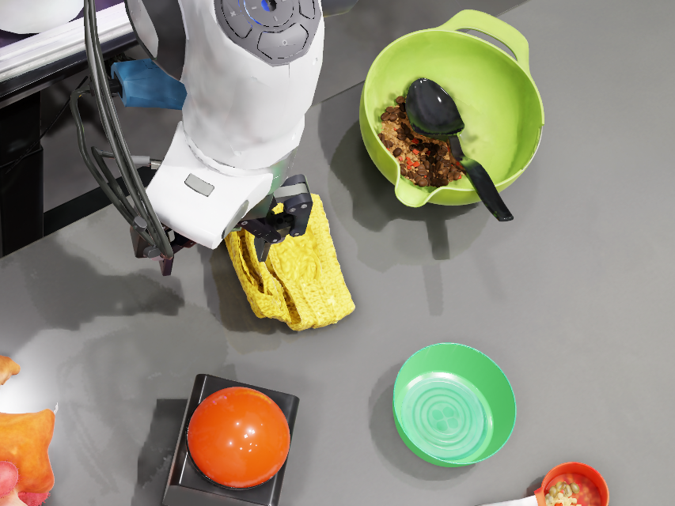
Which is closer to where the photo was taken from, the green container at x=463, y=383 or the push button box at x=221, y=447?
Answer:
push button box
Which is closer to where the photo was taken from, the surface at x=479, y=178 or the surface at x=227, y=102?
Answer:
surface at x=227, y=102
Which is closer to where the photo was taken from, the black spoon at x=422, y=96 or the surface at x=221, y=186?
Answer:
surface at x=221, y=186
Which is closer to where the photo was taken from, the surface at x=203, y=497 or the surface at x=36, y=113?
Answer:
surface at x=203, y=497
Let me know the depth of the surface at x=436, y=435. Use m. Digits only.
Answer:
1.29
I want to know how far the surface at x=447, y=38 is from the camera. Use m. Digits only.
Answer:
1.39
